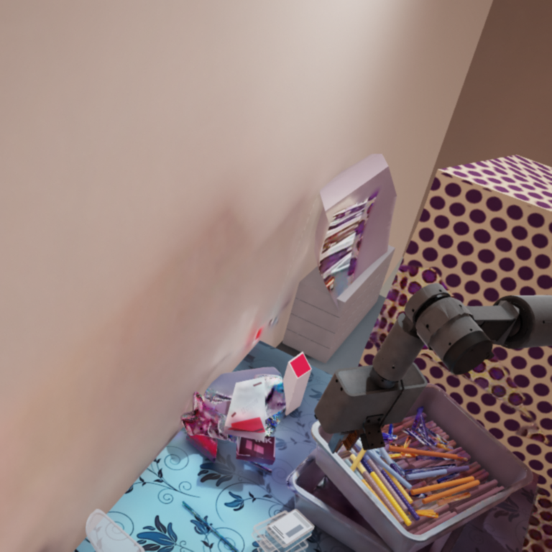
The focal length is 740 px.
> Checking: how far is the clear case at pixel 286,531 from my camera right now, in cm? Reply in plain English.
110.8 cm, roughly.
> I want to know how far the clear case at pixel 286,531 is from the orange pen at pixel 473,484. In cm, please. Reply in plain English.
Close to 32.5 cm.
> What's the depth to the orange pen at pixel 473,484, in cm? Reply in plain English.
That's 120.8 cm.
> Where along the depth axis is the surface at 293,517, counting from the camera, in cm? Reply in plain English.
It's roughly 113.4 cm from the lens.
> How far away from the viewer does the grey organizer tray at pixel 357,495 sit, in cm? Reply in plain English.
Around 113.8 cm.
> What distance is the surface at 514,474 from the camera at, in cm? Reply in plain English.
Estimated at 122.7 cm.
> the depth at the surface at 488,308, in cm? Reply in plain English.
94.0 cm from the camera.
> What distance separates the surface at 384,512 from the camera, in cm? Reply in plain English.
Maybe 107.2 cm.
